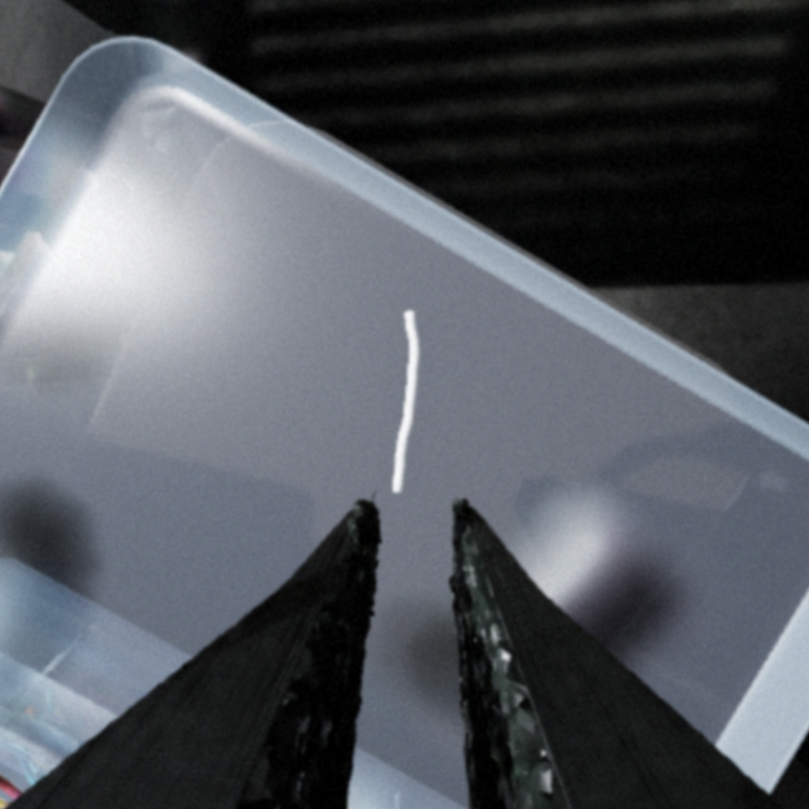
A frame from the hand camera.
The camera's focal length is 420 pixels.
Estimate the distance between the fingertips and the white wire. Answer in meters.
0.043
